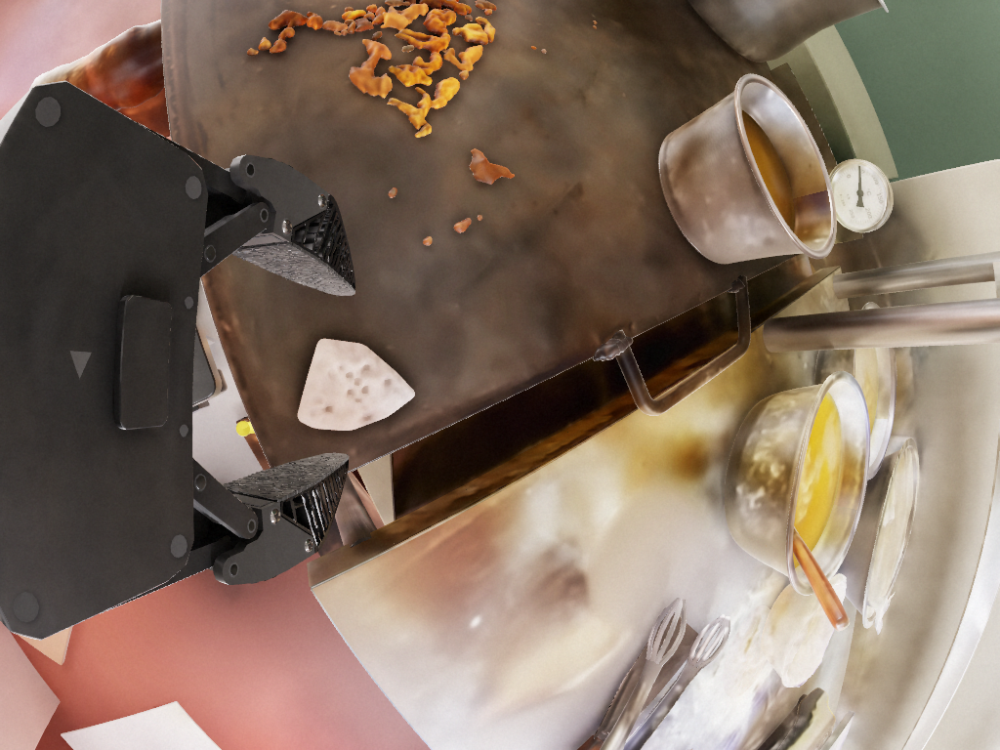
1. Determine the physical width of the pinkish white wedge. [inches]
2.1 inches.
2. The fried food scrap seen at (446, 89) or the temperature gauge, which one's closer?
The fried food scrap.
